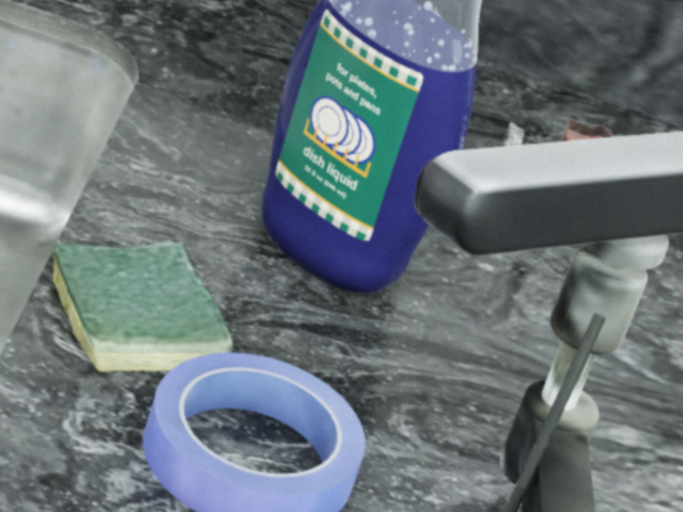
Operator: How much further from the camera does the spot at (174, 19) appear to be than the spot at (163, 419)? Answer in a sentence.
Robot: The depth gap between the spot at (163, 419) and the farther spot at (174, 19) is 0.36 metres.
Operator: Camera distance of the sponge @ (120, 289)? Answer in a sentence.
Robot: From the viewpoint of this photo, the sponge @ (120, 289) is 1.32 metres away.
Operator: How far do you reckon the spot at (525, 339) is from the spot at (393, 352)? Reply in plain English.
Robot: Straight-line distance, the spot at (525, 339) to the spot at (393, 352): 0.09 metres.
